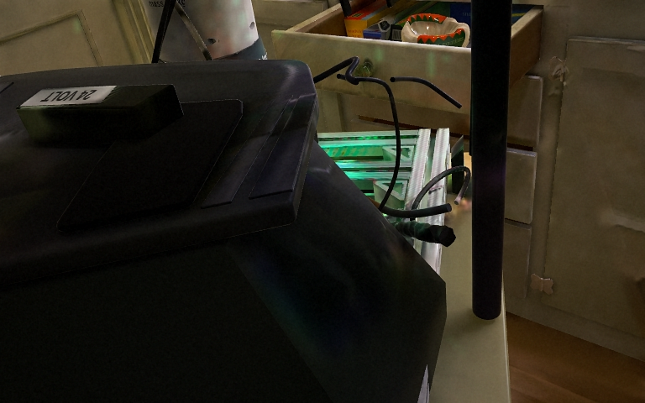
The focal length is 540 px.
**Looking at this photo, what's the depth of the power brick at (154, 141)? Report lengths in mm. Number only.**
333

**What's the straight distance from the power brick at (154, 141) over to the spot at (449, 221)? Report lengths in mm. Number only.**
351

**For the log: distance between the spot at (329, 275) and the spot at (572, 110)? Report lengths in mm. Number only.**
849

**At what distance from the camera does the spot at (10, 337) appear? Report lengths in mm. Number only.**
270

